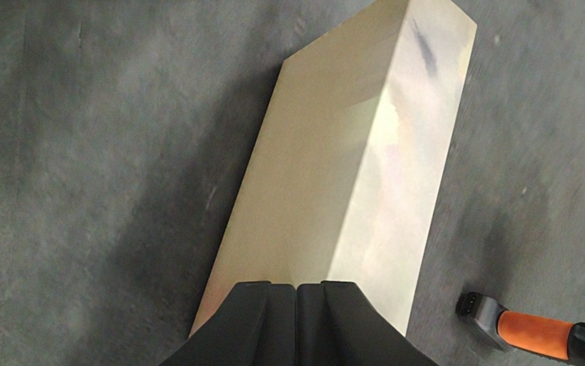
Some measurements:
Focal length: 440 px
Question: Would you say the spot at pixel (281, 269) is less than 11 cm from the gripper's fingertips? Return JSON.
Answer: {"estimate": false}

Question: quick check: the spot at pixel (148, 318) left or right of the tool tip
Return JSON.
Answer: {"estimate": "left"}

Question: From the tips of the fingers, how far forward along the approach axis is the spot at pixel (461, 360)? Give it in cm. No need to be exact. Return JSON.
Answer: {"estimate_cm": 31}

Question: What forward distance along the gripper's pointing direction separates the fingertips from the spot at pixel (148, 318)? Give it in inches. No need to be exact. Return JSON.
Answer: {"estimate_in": 7}

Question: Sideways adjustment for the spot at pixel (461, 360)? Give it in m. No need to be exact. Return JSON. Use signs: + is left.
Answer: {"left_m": -0.18}

